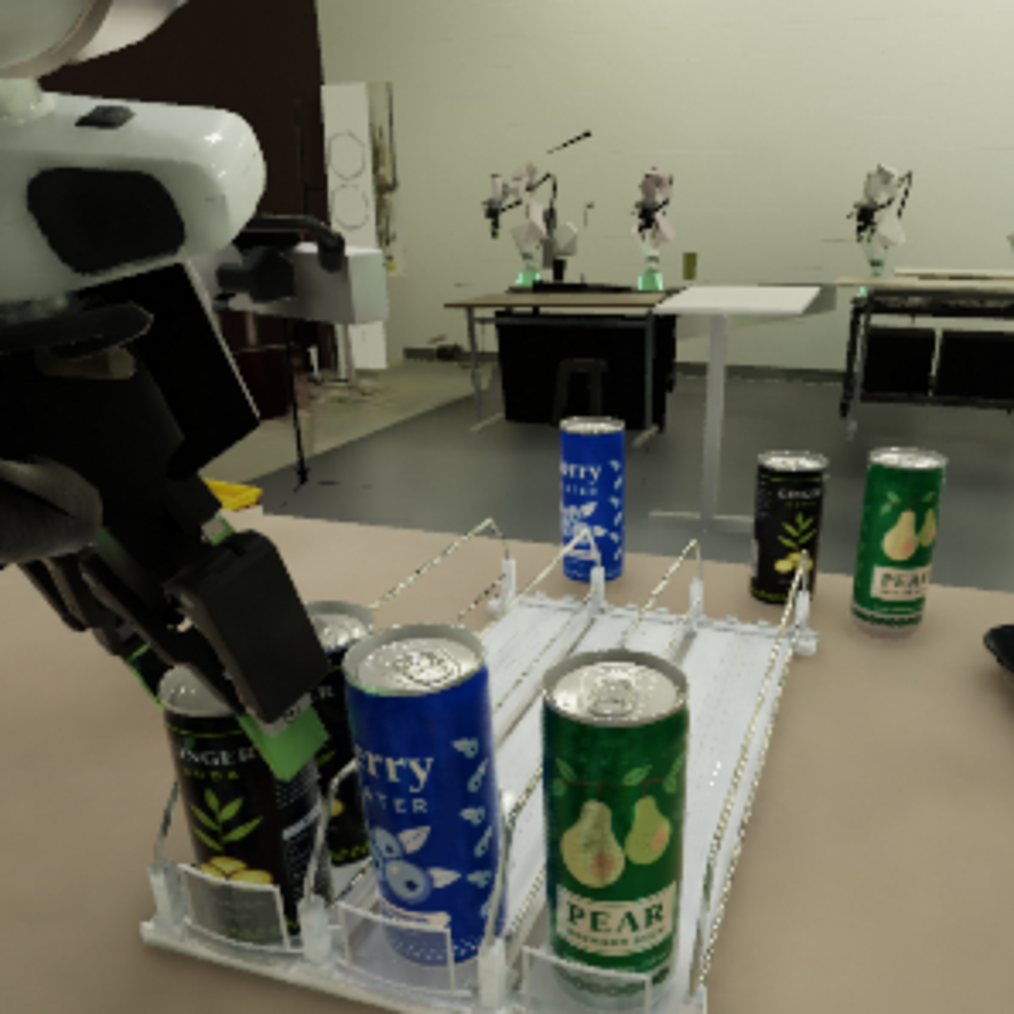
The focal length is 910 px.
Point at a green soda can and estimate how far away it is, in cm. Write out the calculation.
Position in the image: (599, 786)
Edges: (542, 826), (685, 826)
Apparent span = 685 - 542 = 143 px
Physical span ~ 5.0 cm
Distance from the camera = focal length * physical span / apparent span = 910 * 5.0 / 143 = 31.8 cm
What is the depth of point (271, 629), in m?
0.272
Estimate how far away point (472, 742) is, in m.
0.326
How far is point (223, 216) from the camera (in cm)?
21.8
